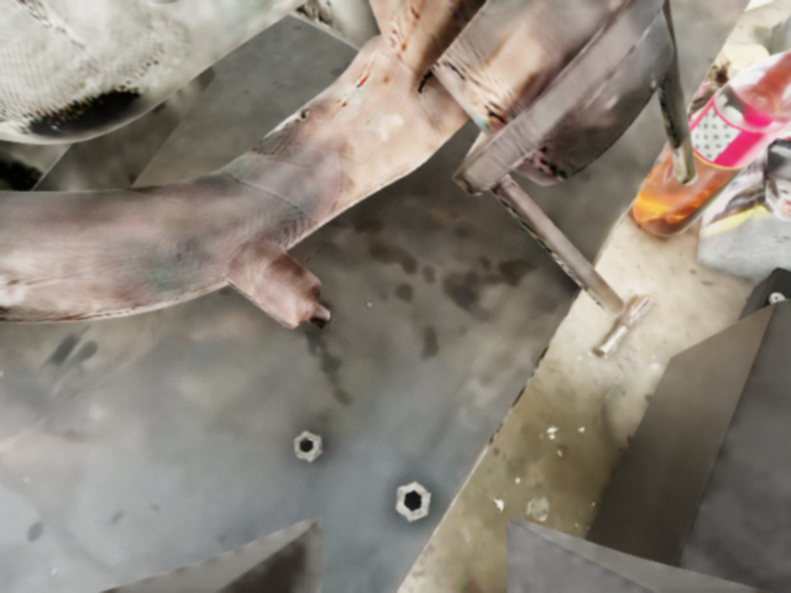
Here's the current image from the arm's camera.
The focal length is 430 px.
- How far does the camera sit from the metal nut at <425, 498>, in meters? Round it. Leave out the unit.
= 0.14
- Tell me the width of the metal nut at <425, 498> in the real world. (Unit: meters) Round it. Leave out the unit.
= 0.01
